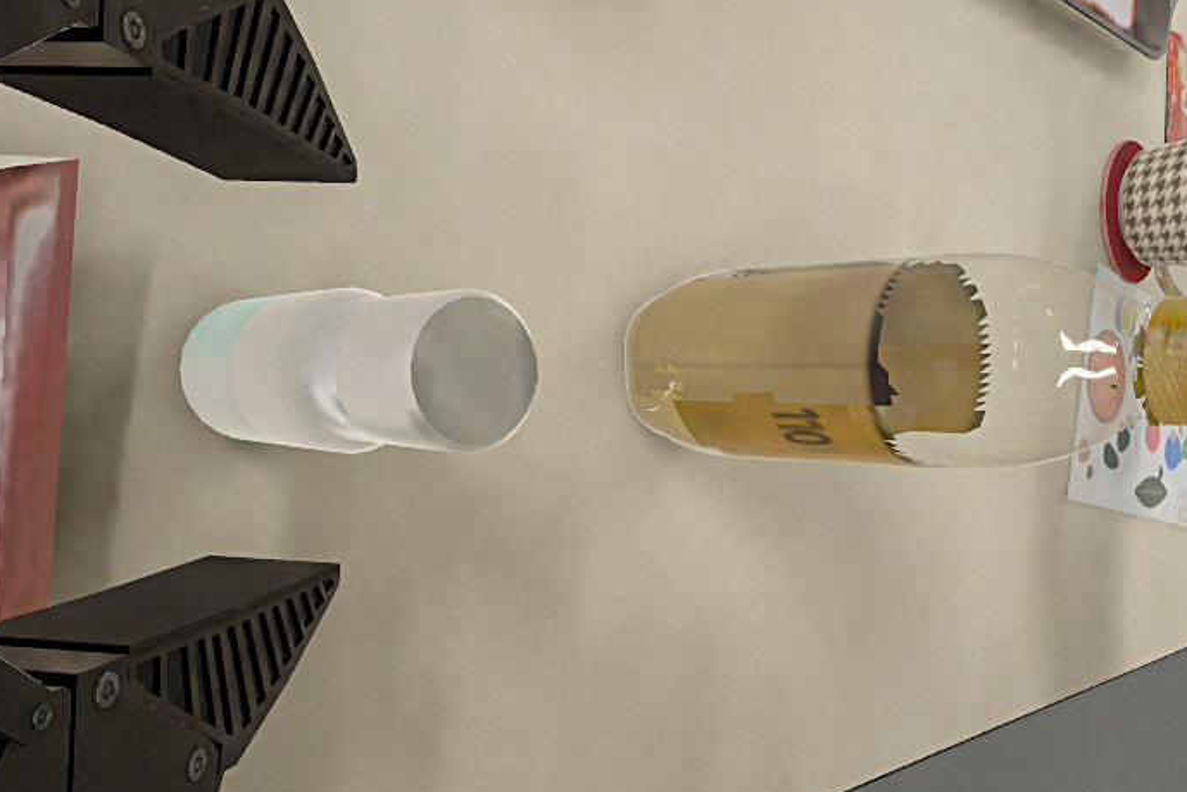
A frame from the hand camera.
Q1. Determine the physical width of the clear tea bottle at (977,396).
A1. ~5.9 cm.

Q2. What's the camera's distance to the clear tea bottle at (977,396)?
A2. ~24.8 cm.

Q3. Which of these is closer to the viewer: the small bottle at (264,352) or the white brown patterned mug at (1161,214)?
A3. The small bottle.

